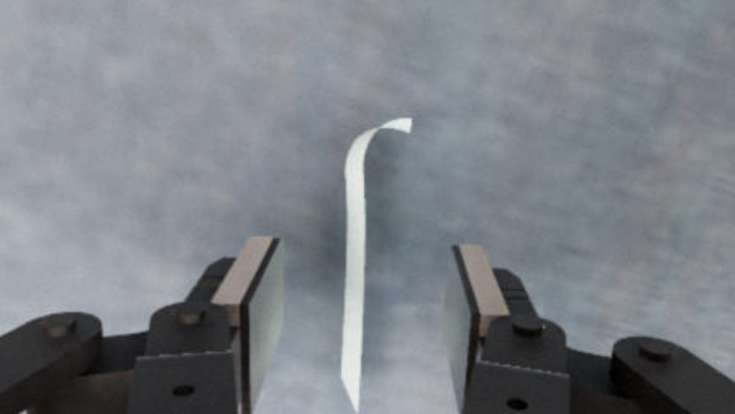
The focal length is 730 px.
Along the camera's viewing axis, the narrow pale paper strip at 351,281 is 17.5 cm out.
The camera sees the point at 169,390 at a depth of 8.5 cm.
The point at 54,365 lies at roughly 10.1 cm from the camera.
